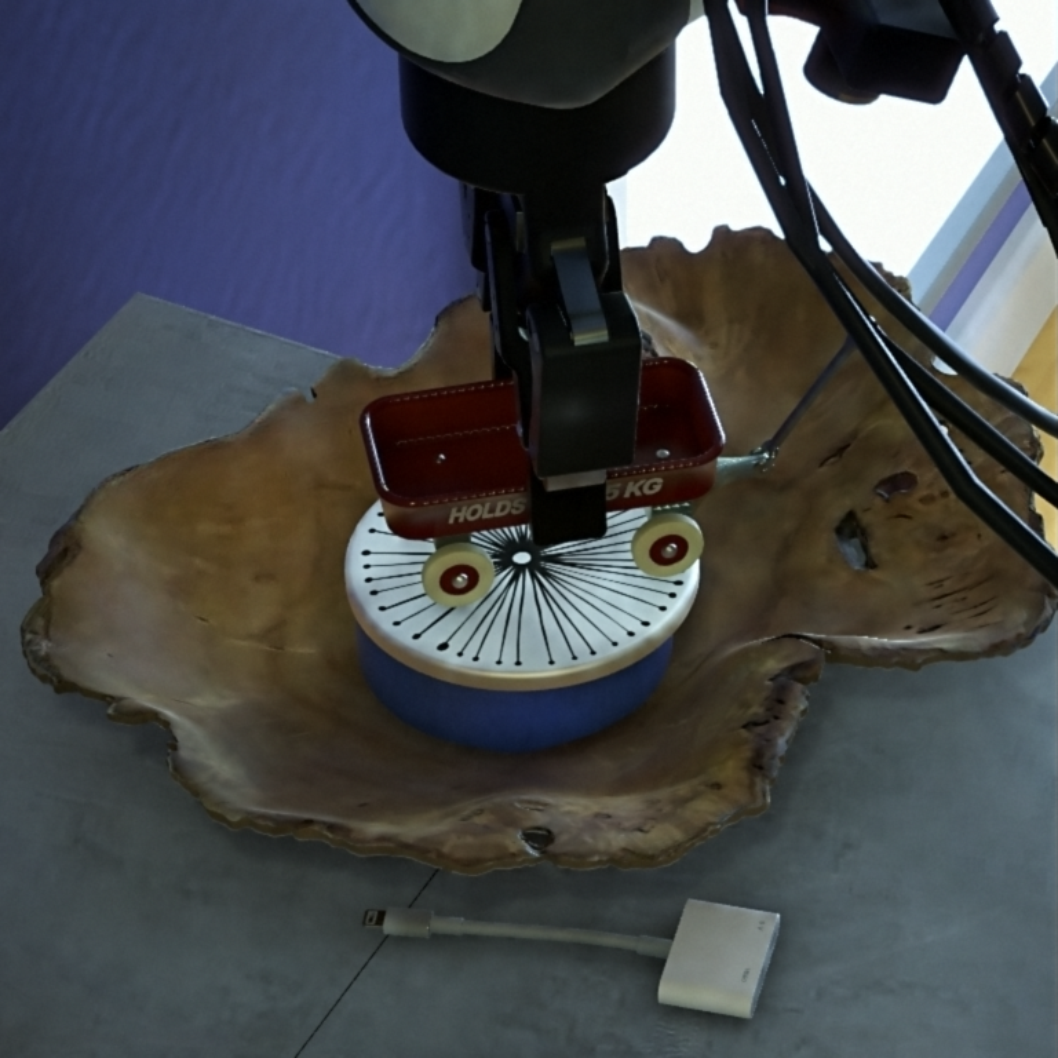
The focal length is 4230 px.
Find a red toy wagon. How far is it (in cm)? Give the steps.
Location: (460, 447)
Opposite edges: (433, 388), (473, 603)
Size in pixels = √((473 − 433)² + (603 − 388)²) = 219 px
Real size ≈ 6.4 cm
Distance from the camera = focal length × real size / size in pixels = 4230 × 6.4 / 219 = 123.6 cm
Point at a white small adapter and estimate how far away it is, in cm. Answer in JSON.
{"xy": [712, 956], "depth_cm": 117.1}
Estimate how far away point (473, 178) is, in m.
1.111
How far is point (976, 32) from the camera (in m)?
1.069
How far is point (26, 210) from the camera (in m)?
1.412
